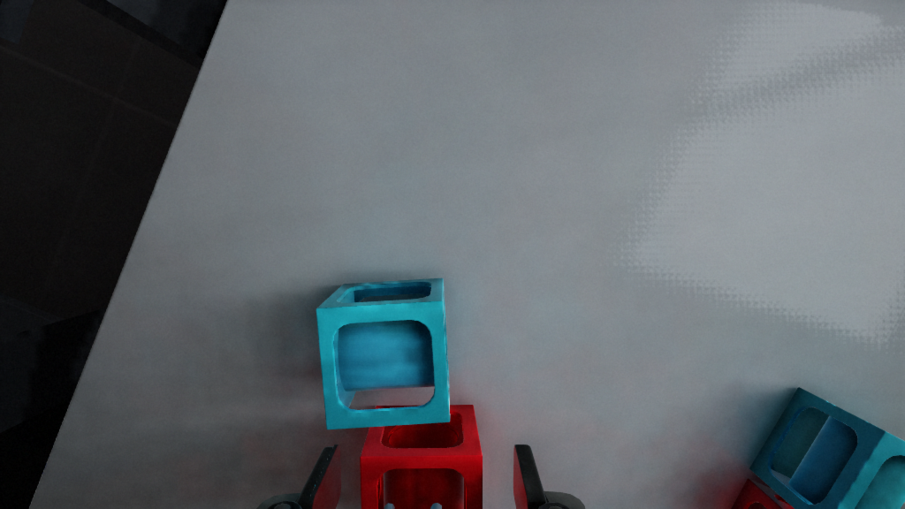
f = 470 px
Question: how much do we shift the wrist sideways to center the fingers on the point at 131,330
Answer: 13.4 cm to the left

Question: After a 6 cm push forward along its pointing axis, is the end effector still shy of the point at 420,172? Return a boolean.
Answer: false

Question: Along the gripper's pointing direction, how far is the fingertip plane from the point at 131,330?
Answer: 2.3 cm

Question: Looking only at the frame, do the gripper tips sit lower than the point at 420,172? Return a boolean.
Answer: true

